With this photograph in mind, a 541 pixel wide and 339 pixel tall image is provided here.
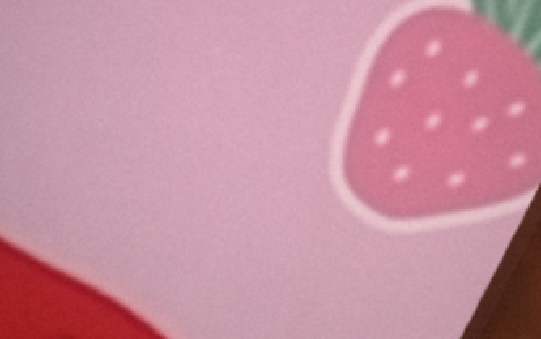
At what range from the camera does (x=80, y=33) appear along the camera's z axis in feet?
1.265

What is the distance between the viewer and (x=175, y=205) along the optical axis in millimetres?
386

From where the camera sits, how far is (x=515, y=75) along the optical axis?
37.8 centimetres

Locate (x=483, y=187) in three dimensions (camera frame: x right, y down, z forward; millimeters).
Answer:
(64, 5, 380)

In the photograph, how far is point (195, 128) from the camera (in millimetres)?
385

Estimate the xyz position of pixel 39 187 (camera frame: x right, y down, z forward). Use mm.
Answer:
(-69, 5, 388)

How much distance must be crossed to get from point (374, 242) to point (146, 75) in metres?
0.085

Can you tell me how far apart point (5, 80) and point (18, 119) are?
12mm

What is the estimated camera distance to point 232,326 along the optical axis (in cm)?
38.7

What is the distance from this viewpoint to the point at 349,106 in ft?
1.251

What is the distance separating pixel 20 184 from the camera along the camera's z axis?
38.9 centimetres

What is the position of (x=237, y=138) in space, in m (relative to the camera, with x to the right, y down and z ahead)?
(-0.010, -0.009, 0.384)

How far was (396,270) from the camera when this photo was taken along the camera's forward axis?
1.256ft

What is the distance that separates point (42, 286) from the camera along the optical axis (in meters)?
0.390
